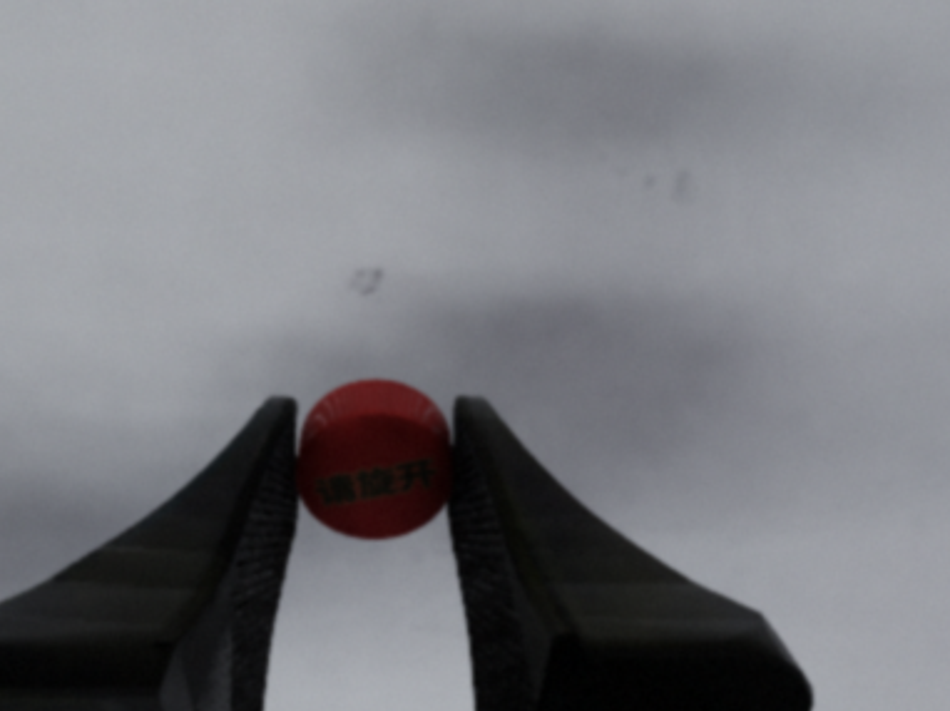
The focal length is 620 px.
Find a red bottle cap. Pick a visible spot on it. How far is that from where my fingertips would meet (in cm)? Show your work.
Where the fingertips would meet: pixel (374, 439), depth ≈ 12.3 cm
Red bottle cap: pixel (361, 486), depth ≈ 11.4 cm
Ahead = object depth - fingertip depth = 11.4 - 12.3 = -0.9 cm
Right of the fingertips ≈ -0.2 cm
Down from the fingertips ≈ 0.8 cm
Total distance = √(ahead² + right² + down²) = √((-0.9)² + (-0.2)² + 0.8²) = 1.2 cm
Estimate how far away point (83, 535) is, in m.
0.202
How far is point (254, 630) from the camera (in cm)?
8.6
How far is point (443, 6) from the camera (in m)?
0.139
